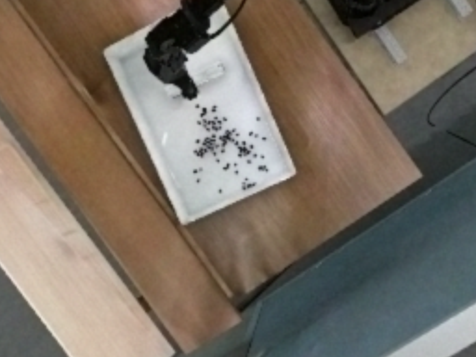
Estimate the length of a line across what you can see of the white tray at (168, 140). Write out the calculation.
True size ≈ 25.7 cm
Edge pixels: (141, 136), (258, 83)
Size in the image = √((258 - 141)² + (136 - 83)²) = 128 px
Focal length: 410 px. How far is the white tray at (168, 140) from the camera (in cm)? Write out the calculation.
Depth = focal length × true size / size in the image = 410 × 25.7 / 128 = 82.3 cm
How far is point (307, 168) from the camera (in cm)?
83.3
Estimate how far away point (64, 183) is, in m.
0.768
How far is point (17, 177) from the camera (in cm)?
75.6
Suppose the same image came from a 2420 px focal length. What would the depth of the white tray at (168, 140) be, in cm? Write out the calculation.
Depth = focal length × true size / size in the image = 2420 × 25.7 / 128 = 485.9 cm
